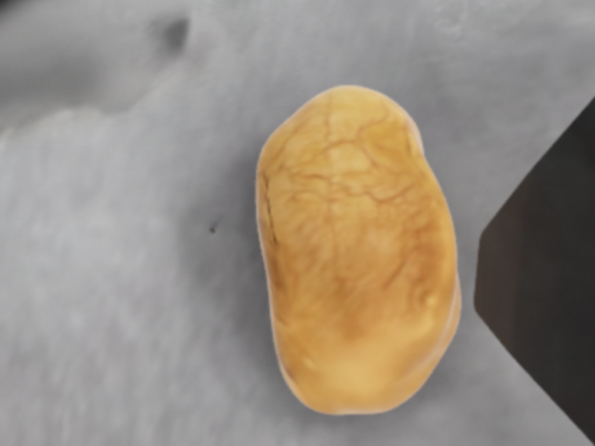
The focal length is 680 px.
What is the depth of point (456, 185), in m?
0.223
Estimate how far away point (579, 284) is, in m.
0.070
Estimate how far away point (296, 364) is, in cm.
16.5
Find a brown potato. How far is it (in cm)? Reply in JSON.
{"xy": [390, 266], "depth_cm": 15.6}
